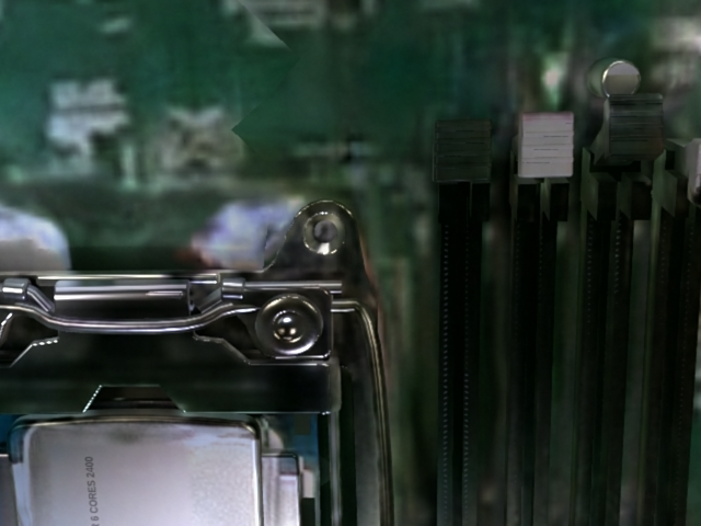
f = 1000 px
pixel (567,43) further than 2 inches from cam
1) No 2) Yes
2
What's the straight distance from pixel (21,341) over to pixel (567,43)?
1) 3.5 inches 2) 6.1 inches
1
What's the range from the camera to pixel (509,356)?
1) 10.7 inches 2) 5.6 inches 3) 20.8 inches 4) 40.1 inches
2
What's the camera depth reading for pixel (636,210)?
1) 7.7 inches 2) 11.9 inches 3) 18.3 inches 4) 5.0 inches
4
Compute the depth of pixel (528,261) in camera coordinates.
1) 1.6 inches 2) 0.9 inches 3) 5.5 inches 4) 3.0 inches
3
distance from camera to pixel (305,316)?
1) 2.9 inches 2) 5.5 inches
2
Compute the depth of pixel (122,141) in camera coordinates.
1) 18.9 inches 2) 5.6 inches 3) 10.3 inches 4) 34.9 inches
2
